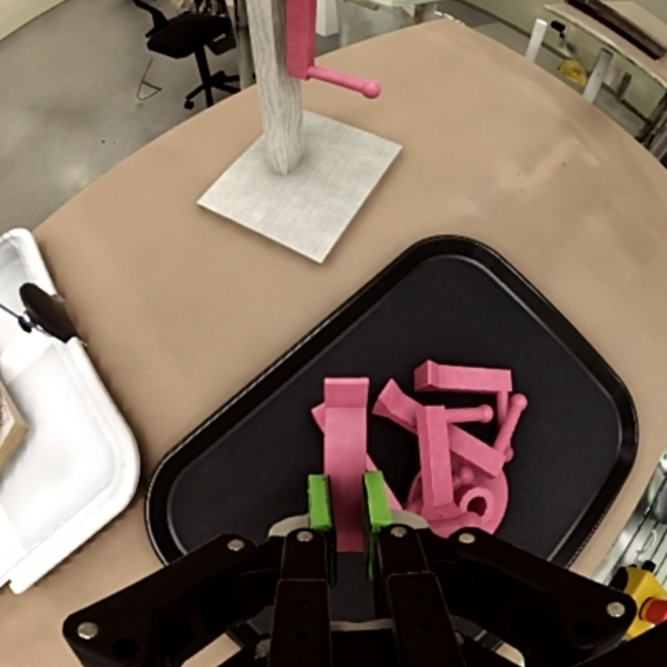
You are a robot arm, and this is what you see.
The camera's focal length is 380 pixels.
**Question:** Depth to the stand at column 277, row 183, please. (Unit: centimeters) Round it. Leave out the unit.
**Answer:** 31

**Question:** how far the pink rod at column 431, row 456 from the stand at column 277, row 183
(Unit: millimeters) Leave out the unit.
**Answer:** 254

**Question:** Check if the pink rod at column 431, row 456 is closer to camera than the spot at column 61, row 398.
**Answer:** yep

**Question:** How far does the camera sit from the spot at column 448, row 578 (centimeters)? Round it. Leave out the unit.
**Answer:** 9

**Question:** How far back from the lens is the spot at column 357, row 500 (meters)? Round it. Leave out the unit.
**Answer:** 0.14

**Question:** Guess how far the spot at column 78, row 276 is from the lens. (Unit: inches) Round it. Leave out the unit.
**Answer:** 11

